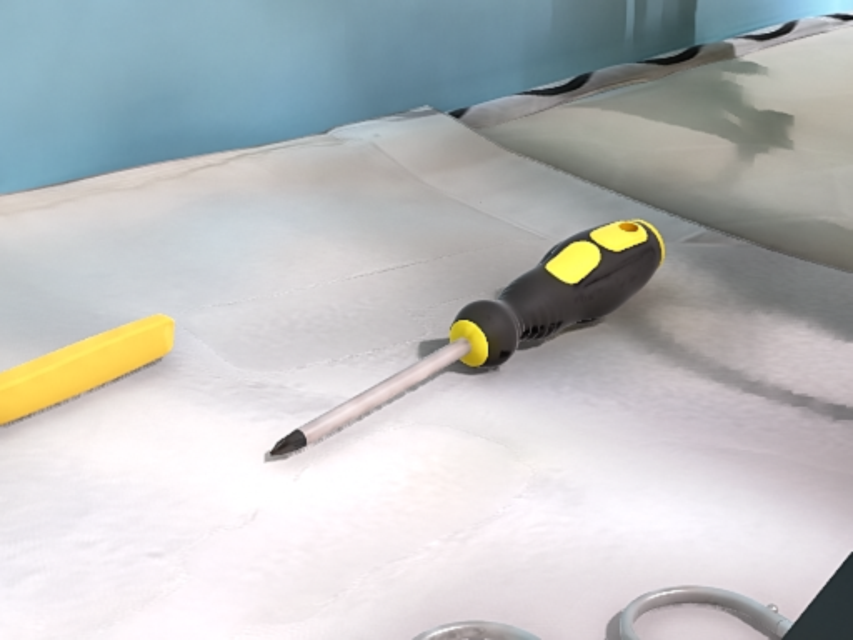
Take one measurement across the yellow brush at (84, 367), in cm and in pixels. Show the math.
True size ≈ 1.6 cm
Edges: (75, 343), (93, 388)
Apparent size = √((93 − 75)² + (388 − 343)²) = 48 px
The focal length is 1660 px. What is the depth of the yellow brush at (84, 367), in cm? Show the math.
Distance = focal length × true size / apparent size = 1660 × 1.6 / 48 = 55.3 cm
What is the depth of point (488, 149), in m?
0.806
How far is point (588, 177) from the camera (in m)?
0.791
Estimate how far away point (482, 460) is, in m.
0.531
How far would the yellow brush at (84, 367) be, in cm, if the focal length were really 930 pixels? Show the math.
Distance = focal length × true size / apparent size = 930 × 1.6 / 48 = 31.0 cm
